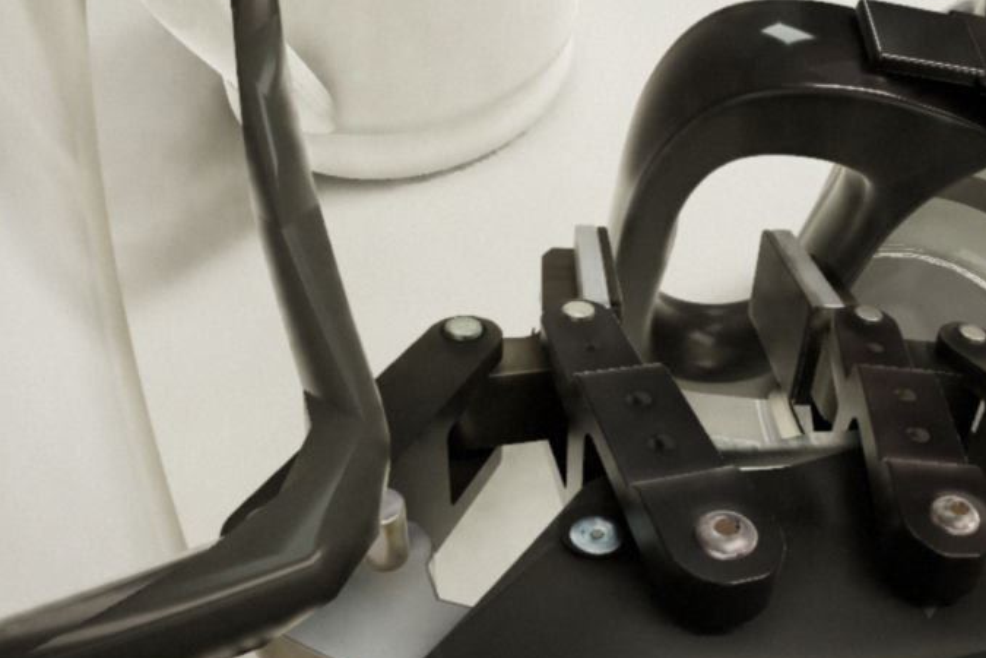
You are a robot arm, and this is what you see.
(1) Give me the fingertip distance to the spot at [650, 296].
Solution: Approx. 1.4 cm.
